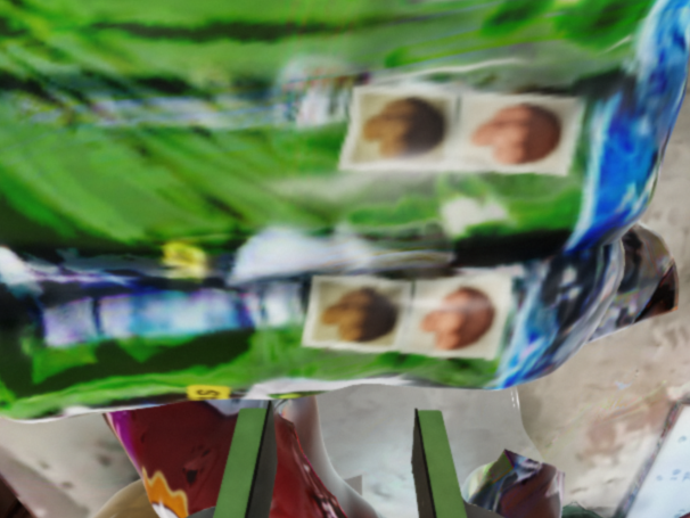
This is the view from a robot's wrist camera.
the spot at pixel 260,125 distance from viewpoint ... 3.8 inches
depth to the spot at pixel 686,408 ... 9.9 inches
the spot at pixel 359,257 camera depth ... 4.1 inches
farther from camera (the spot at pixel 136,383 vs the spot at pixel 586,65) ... The spot at pixel 136,383
